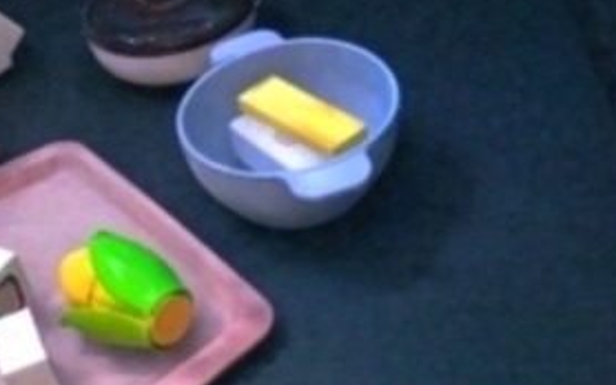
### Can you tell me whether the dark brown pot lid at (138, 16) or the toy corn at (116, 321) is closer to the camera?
The toy corn

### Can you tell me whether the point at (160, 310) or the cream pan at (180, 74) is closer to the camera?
The point at (160, 310)

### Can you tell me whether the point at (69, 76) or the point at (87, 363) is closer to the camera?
The point at (87, 363)

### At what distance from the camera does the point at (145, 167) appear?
About 25.9 in

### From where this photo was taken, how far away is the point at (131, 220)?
About 24.3 in

